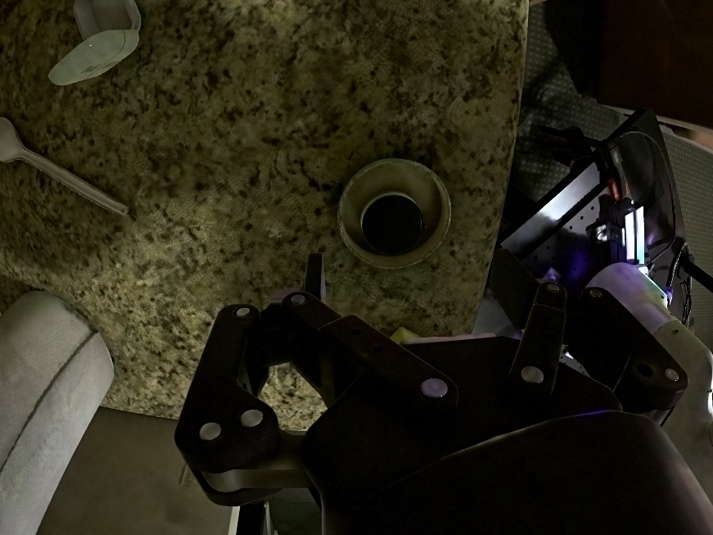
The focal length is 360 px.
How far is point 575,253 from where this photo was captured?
1.704ft

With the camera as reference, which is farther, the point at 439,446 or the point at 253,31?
the point at 253,31

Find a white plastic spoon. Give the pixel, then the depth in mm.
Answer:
(2, 151), 175 mm

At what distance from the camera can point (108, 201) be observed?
0.22 metres

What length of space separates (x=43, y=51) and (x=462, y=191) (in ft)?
1.09

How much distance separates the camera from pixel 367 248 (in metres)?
0.25

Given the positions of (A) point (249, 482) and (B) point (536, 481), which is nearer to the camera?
(B) point (536, 481)

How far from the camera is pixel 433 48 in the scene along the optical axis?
19.3 centimetres

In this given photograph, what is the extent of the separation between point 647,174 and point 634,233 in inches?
4.77

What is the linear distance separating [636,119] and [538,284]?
1.804 feet

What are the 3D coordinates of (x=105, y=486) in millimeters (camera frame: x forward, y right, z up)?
(1133, -1126, -994)

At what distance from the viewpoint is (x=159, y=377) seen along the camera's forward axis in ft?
0.98

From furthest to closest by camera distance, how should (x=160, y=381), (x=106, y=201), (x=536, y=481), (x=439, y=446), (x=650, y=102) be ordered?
(x=650, y=102)
(x=160, y=381)
(x=106, y=201)
(x=439, y=446)
(x=536, y=481)

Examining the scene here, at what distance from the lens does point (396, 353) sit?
8.6 centimetres

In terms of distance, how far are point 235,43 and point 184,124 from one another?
0.06m

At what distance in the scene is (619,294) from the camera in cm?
42.8

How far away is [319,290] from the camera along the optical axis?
12.7 centimetres

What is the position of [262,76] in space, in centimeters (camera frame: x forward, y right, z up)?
(19.5, -5.7, 11.7)
